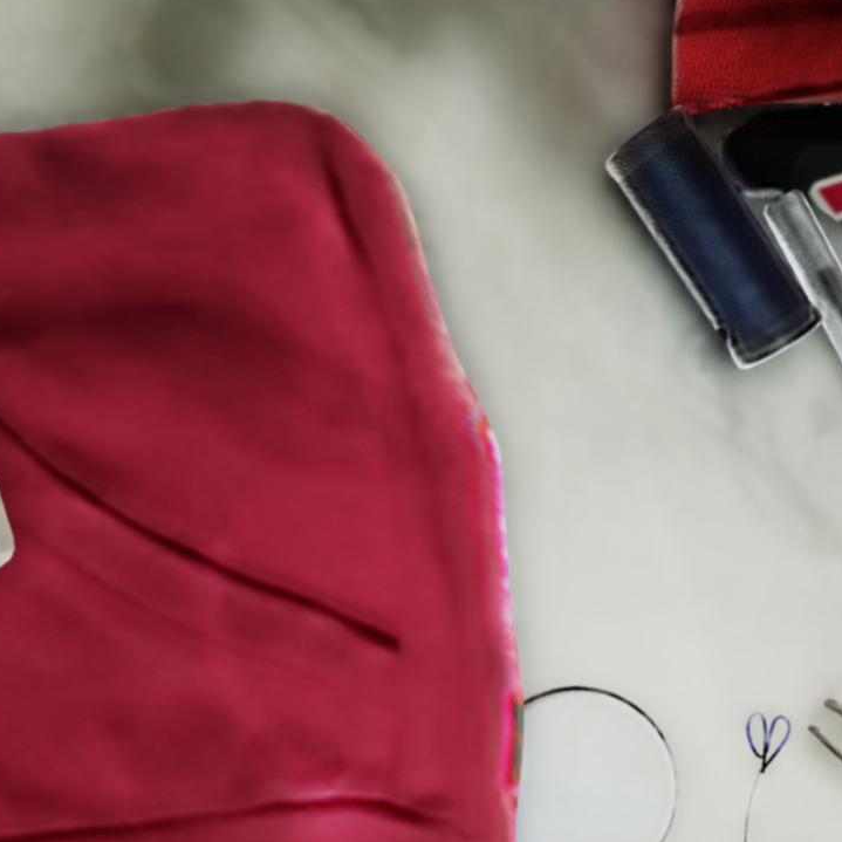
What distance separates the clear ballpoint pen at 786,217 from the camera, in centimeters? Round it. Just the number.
23

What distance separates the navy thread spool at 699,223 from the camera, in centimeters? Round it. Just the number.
22

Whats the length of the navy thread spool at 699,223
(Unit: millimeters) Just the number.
60

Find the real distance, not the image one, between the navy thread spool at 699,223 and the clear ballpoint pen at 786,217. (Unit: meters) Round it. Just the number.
0.03

